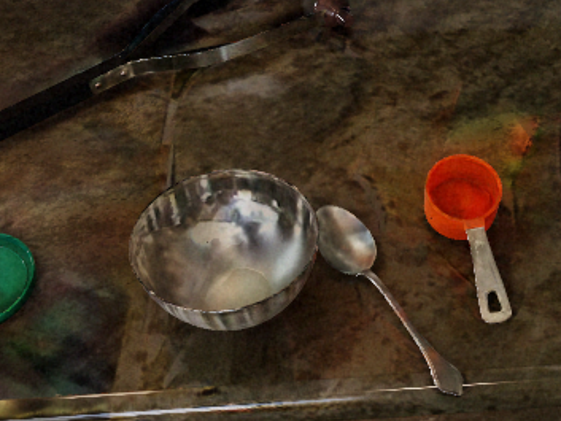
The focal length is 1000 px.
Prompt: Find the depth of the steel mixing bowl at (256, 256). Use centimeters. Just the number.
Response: 71.0

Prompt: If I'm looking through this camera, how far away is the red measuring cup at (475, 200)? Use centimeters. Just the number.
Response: 71.5

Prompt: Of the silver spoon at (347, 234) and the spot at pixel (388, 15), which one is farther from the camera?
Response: spot at pixel (388, 15)

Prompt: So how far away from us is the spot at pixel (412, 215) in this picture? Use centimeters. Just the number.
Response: 72.8

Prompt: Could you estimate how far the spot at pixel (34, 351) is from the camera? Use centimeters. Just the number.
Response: 68.6

